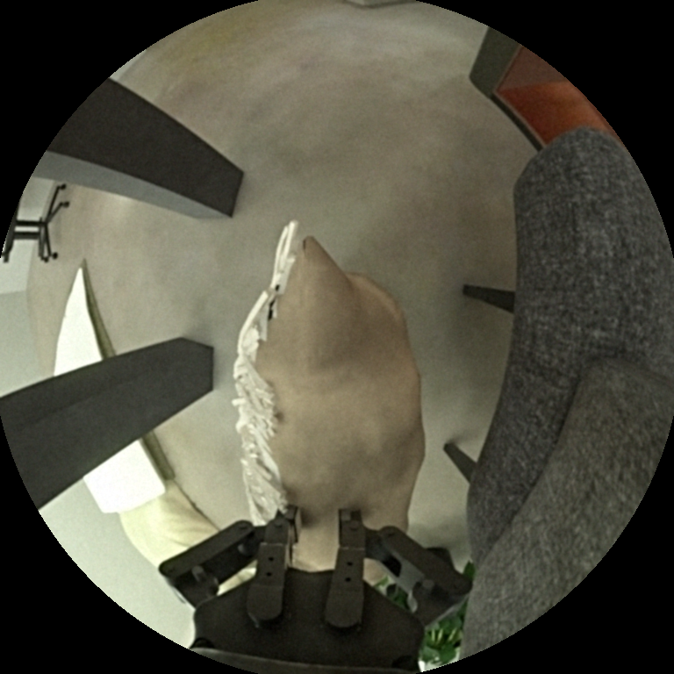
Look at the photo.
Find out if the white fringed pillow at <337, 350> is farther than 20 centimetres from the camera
no

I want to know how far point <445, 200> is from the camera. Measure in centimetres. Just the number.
45.9

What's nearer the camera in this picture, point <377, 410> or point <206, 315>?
point <377, 410>

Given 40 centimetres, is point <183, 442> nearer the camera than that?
no

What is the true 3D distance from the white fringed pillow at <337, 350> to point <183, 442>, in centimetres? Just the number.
95.4

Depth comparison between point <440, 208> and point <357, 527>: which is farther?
point <440, 208>

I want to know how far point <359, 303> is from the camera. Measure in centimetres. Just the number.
10.8

